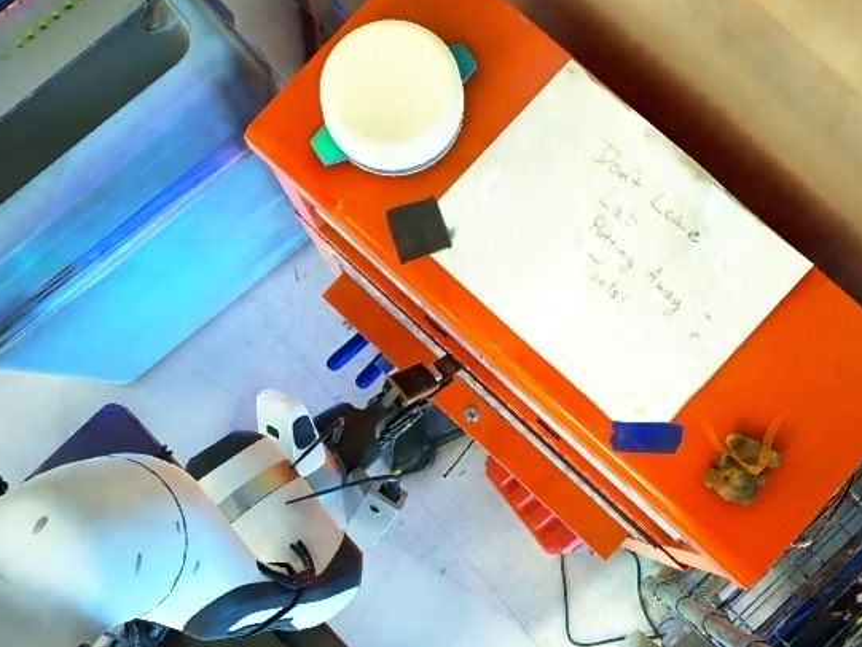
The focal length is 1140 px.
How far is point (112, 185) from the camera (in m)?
1.205
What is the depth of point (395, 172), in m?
1.006
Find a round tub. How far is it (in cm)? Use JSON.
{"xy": [400, 91], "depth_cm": 96.2}
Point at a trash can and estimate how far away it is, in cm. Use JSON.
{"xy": [206, 266], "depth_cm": 169.9}
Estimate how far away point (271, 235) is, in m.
1.806
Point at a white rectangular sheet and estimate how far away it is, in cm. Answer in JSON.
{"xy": [588, 172], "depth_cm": 101.1}
